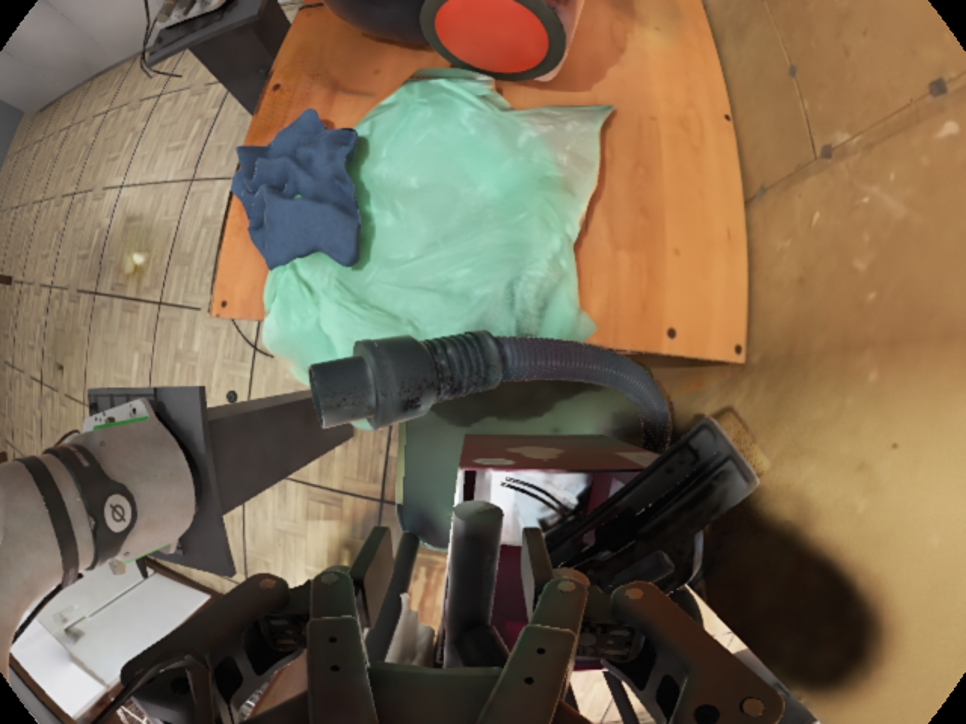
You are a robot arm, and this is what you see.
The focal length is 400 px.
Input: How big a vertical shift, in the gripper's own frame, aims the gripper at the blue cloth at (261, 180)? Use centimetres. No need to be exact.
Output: 23 up
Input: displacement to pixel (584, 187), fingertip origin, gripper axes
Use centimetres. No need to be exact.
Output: 10 right, 21 up and 20 forward
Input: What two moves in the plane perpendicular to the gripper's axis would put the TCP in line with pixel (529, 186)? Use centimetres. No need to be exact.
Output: 5 right and 21 up
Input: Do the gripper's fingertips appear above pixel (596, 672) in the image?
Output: Yes
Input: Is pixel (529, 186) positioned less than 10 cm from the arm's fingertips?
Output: No
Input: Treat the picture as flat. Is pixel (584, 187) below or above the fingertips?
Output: Above
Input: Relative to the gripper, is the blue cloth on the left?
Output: Yes
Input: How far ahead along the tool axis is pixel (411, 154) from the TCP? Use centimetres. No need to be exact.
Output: 21
